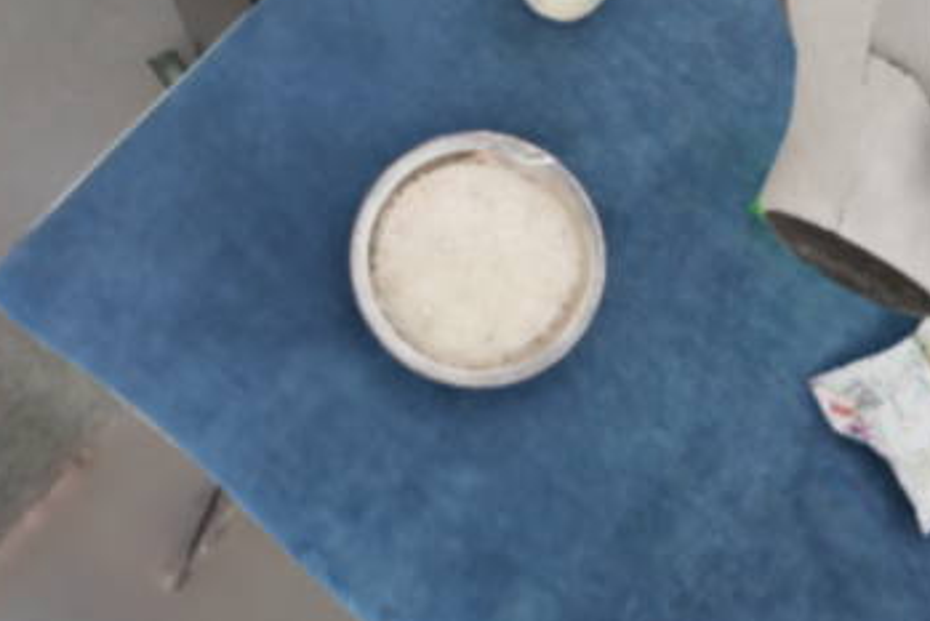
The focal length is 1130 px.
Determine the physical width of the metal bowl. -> 5.2 inches
